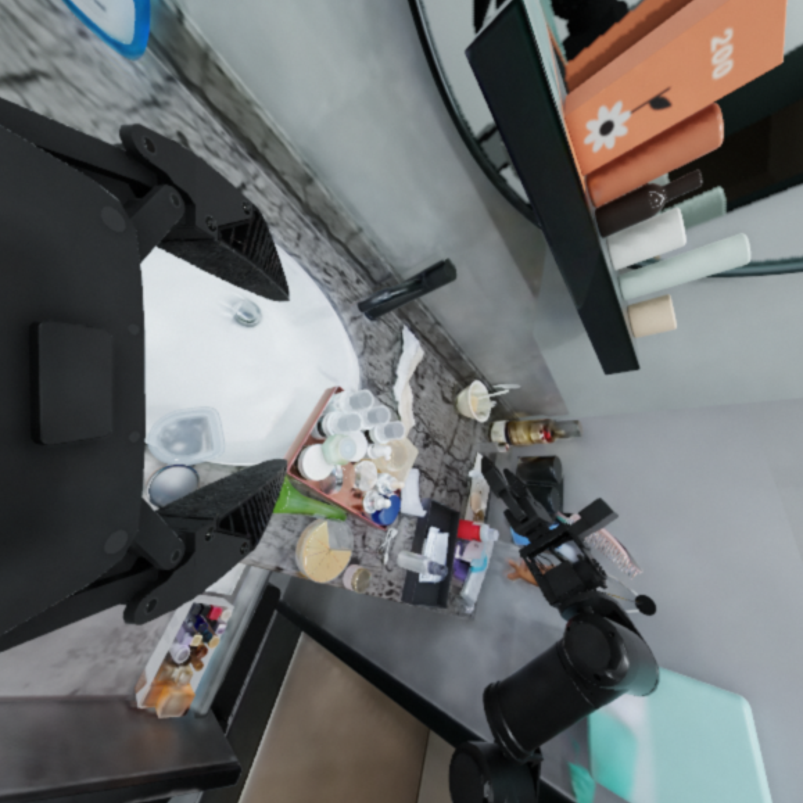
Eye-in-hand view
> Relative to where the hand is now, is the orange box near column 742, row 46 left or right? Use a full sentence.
From the hand's current position, the orange box near column 742, row 46 is to the right.
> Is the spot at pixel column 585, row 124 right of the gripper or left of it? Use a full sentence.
The spot at pixel column 585, row 124 is positioned to the gripper's right.
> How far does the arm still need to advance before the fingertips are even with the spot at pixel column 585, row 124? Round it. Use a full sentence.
Measured along the approach axis, the fingertips are short of the spot at pixel column 585, row 124 by 4 inches.
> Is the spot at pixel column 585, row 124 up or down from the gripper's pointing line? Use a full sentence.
To aim directly at the spot at pixel column 585, row 124, the end effector must shift, in its own frame, up.
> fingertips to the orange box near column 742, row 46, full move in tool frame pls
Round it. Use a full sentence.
In the end effector's own frame, reaching the orange box near column 742, row 46 takes a move of 12 inches right, 10 inches up and 2 inches forward.
